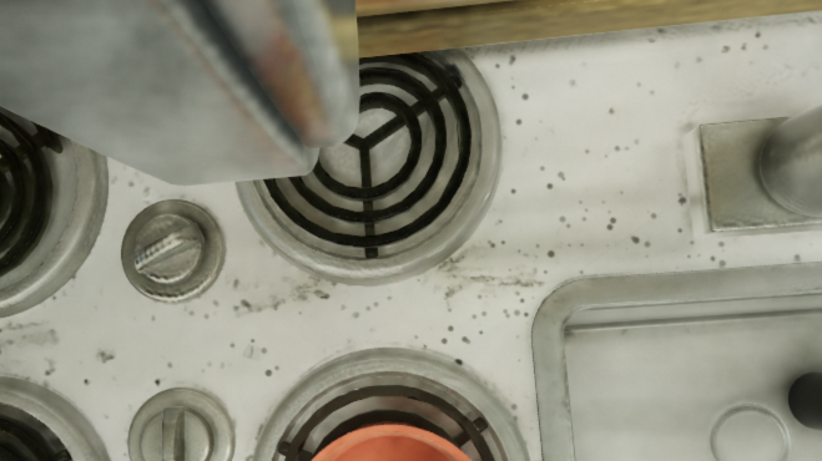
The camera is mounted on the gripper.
Tell me the width of the hob knob at <169, 244> in the real world. I need it in centimetres. Just the number.
3.6
